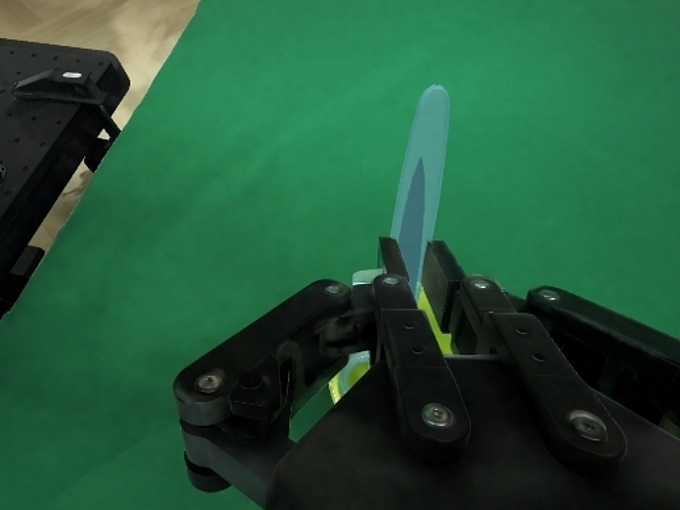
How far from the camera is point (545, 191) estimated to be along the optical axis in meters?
0.338

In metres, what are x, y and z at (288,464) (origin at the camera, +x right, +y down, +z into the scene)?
(-0.009, 0.036, 0.068)

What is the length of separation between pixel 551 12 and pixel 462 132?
175 millimetres

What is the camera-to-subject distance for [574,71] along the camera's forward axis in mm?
391

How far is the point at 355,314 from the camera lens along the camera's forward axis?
0.382 feet

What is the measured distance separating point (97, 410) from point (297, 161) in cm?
24.9

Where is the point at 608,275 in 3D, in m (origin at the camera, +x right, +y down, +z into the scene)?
(0.198, 0.015, 0.305)

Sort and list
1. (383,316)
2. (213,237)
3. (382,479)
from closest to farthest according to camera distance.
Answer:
(382,479) → (383,316) → (213,237)

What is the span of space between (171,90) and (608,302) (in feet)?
1.443

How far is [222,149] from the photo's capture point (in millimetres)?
364

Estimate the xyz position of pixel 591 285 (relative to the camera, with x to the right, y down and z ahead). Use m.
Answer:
(0.184, 0.022, 0.302)

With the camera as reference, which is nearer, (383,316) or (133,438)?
(383,316)

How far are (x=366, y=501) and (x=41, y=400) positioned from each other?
30.7cm

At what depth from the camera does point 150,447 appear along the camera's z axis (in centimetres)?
25.5

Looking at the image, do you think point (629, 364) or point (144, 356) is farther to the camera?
point (144, 356)

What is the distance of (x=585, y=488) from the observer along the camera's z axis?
66mm

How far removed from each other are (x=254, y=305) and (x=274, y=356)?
0.708ft

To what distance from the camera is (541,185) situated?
0.341 m

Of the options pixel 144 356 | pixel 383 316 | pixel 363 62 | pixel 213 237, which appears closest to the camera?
pixel 383 316

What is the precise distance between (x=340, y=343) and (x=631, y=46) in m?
0.468

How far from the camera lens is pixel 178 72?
41.1 centimetres

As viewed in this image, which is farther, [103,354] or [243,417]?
[103,354]

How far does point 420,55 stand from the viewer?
402 millimetres
